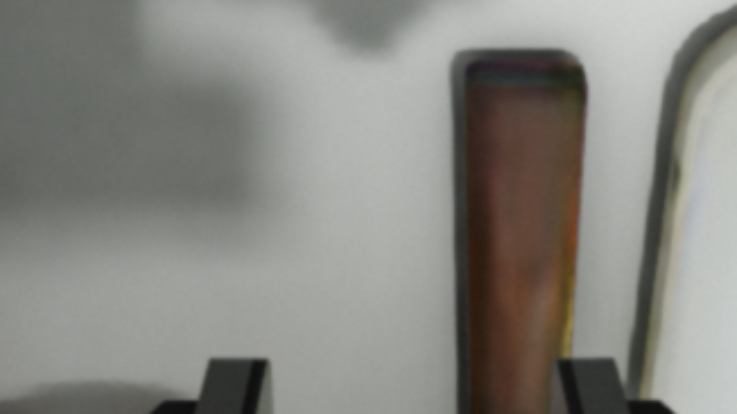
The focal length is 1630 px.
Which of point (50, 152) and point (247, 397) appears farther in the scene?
point (50, 152)

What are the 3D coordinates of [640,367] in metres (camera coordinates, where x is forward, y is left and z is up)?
(0.307, -0.051, -0.030)

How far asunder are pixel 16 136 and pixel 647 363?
0.395ft

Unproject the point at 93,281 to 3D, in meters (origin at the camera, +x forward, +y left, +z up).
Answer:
(0.302, 0.051, -0.014)

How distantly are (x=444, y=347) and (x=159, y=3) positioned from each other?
0.275 ft

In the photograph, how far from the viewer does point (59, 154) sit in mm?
289

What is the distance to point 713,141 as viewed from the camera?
26.9 centimetres

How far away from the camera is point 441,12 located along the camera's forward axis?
0.27 metres

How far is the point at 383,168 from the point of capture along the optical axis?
0.945ft

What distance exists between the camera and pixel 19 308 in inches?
12.02

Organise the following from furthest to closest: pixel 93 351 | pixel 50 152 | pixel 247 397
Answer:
pixel 93 351 > pixel 50 152 > pixel 247 397

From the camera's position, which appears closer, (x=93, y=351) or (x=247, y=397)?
(x=247, y=397)

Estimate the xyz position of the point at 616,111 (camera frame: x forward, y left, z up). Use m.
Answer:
(0.281, -0.043, 0.016)

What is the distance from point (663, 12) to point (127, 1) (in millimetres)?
89

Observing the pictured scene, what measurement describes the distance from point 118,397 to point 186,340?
0.02m

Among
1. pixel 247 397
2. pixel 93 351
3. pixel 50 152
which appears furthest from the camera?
pixel 93 351

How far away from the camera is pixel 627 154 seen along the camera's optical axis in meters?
0.28

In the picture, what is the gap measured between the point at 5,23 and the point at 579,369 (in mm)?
136

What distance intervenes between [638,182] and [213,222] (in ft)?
0.25

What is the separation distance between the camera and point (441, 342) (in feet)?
1.00

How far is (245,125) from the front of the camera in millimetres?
285

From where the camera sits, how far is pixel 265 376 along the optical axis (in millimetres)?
184
